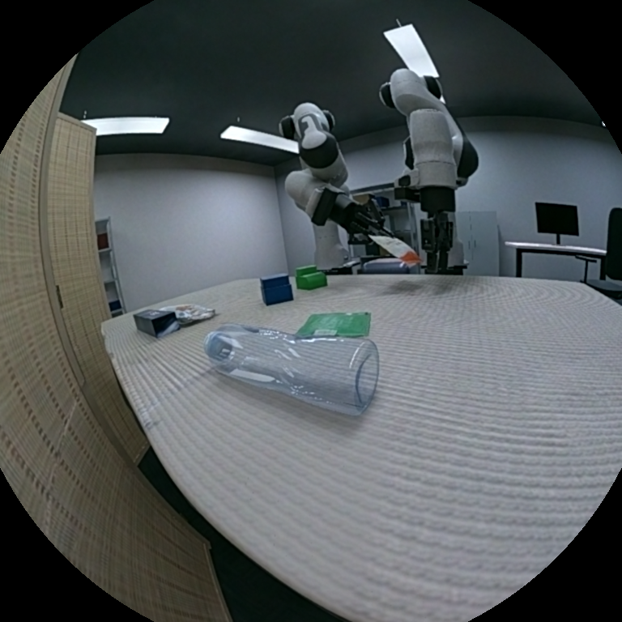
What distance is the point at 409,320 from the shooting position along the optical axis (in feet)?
1.044

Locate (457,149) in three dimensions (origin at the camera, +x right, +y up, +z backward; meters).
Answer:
(0.319, 0.353, -0.371)

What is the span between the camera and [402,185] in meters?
0.417

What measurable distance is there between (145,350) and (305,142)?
0.564 meters

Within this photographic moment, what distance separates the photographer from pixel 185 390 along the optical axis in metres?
0.210

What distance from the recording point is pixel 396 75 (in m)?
0.419

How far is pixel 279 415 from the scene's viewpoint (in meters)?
0.166

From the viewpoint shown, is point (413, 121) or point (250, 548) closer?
point (250, 548)

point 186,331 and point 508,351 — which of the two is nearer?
point 508,351

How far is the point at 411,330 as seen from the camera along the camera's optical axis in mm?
285

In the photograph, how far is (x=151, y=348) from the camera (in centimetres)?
34.1

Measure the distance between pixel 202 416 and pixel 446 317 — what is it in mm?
321

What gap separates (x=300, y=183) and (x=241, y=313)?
1.215 feet

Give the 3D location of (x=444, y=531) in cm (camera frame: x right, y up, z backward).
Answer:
(5.8, -9.6, -6.1)

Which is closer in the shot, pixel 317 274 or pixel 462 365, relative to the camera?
pixel 462 365

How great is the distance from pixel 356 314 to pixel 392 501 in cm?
29.7

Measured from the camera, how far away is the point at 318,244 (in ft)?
3.310
